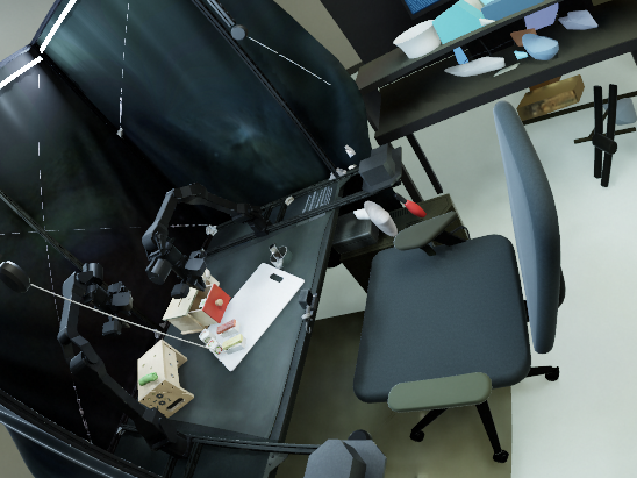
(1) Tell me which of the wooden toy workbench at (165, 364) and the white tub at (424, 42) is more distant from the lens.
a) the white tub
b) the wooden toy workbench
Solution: a
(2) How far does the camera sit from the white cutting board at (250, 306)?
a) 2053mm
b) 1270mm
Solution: b
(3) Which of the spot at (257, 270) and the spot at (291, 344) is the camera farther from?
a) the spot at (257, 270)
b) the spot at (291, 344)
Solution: a
